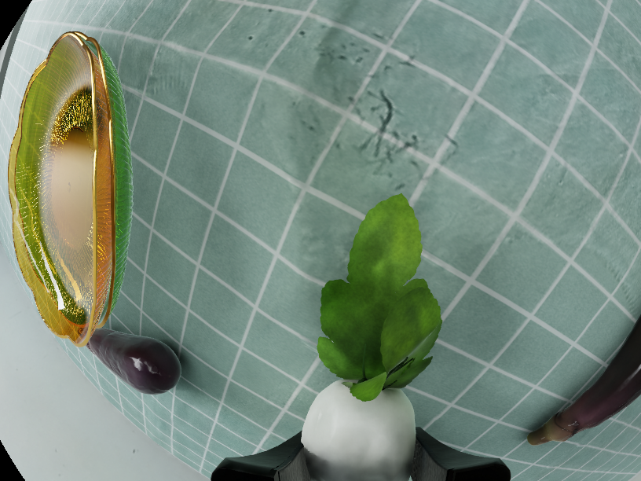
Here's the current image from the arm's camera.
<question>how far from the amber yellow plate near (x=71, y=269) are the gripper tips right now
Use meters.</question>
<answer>0.276</answer>
